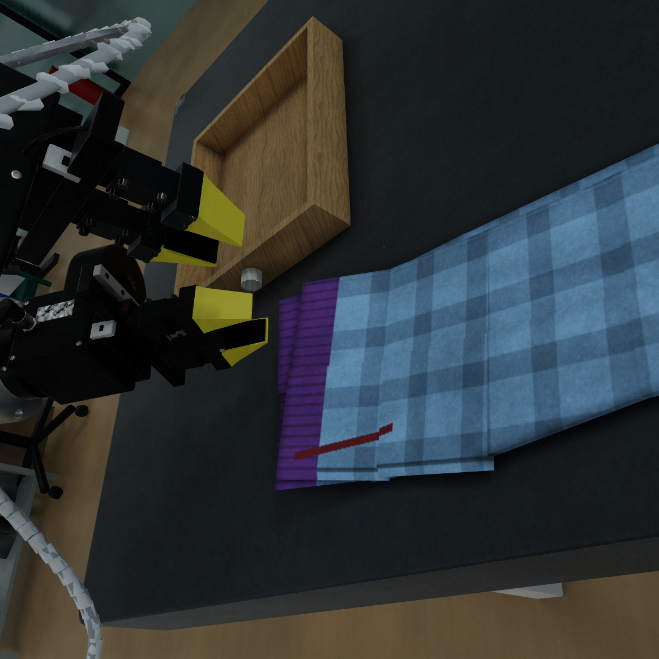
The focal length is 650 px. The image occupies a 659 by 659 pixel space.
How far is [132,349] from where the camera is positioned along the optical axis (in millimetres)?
482

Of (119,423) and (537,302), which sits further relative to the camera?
(119,423)

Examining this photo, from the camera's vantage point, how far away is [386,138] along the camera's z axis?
51.6 cm

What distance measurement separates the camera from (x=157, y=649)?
189.2cm

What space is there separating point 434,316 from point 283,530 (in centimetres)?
18.4

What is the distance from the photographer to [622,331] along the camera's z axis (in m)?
0.299

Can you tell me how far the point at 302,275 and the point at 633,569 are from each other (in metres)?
0.322

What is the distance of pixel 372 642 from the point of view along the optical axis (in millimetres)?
1317

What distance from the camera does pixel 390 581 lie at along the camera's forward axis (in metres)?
0.379

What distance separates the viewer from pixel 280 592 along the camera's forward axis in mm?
432

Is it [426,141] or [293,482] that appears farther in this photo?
[426,141]

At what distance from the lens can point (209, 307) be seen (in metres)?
0.440

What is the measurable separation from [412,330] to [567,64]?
190 mm

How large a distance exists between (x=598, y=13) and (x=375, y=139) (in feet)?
0.626

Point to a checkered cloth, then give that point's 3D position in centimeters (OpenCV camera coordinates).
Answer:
(450, 381), at (6.9, 3.0, 36.8)

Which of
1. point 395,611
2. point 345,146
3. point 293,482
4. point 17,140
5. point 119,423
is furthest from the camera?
point 395,611

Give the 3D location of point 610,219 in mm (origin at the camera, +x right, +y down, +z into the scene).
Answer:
(142, -56, 324)

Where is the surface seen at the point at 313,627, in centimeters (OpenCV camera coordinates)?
(-3.5, 66.4, 145.4)
